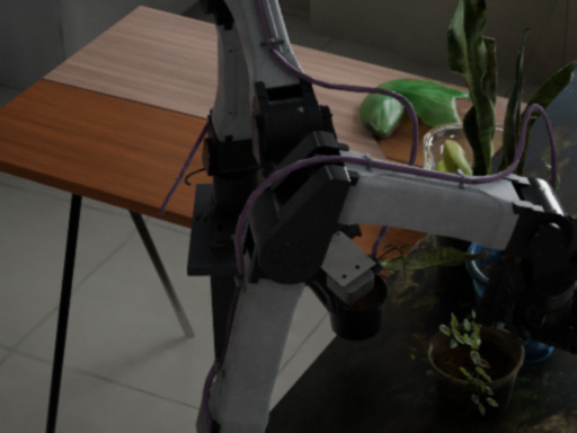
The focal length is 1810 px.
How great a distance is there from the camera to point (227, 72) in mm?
2256

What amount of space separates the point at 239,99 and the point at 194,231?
0.247 m

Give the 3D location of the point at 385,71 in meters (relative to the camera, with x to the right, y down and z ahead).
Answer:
(0.179, -0.265, 3.314)

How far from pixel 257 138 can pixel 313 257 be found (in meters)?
0.331

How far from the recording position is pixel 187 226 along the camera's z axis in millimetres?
2934

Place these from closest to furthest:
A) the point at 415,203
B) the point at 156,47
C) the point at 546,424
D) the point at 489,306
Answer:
the point at 415,203, the point at 489,306, the point at 546,424, the point at 156,47

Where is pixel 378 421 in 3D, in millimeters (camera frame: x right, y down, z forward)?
(105, 239, 2117)

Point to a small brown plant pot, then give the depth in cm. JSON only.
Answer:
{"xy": [493, 360], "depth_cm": 214.9}

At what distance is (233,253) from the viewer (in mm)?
2410

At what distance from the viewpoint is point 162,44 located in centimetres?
342.5

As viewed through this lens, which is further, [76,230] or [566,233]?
[76,230]

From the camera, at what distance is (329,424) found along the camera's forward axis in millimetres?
2114

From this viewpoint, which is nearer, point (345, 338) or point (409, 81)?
point (345, 338)

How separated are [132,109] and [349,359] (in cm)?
112.3

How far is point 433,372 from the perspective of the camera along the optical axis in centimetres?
209.8

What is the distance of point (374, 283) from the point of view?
219.5cm

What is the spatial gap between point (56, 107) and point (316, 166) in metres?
1.584

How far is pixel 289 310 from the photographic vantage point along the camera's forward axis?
1768mm
